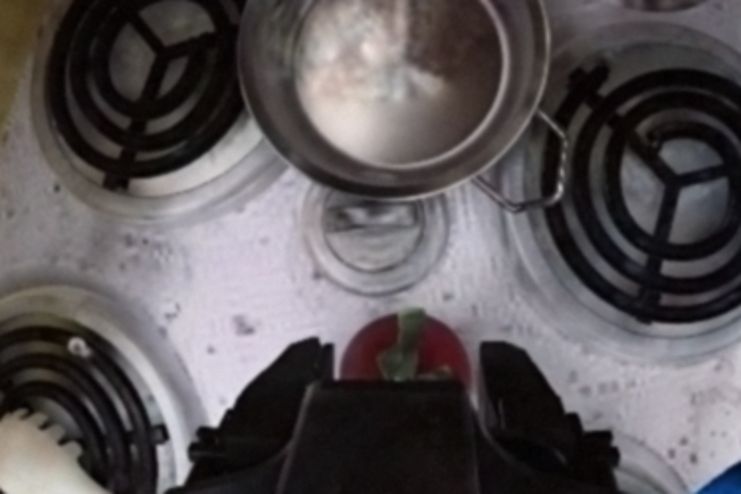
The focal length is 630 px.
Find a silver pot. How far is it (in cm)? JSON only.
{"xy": [464, 46], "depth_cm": 21.6}
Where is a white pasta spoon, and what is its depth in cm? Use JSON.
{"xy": [10, 457], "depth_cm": 18.1}
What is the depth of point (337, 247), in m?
0.22
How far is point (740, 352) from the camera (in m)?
0.23
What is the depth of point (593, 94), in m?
0.22
